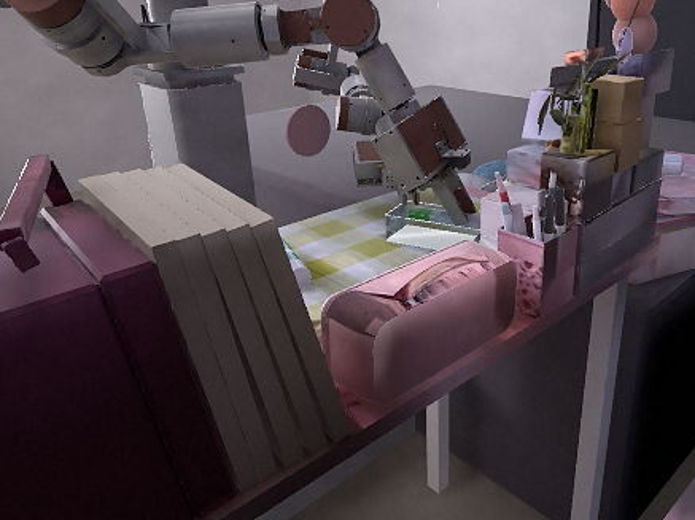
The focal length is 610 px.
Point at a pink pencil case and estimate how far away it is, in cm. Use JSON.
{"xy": [422, 310], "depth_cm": 54.4}
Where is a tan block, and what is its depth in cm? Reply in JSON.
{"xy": [627, 91], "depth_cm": 69.7}
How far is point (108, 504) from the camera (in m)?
0.382
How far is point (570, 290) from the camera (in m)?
0.726
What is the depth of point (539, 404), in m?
1.196
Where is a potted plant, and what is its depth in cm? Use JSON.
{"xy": [584, 194], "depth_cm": 68.6}
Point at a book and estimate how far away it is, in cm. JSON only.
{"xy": [260, 226], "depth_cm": 40.1}
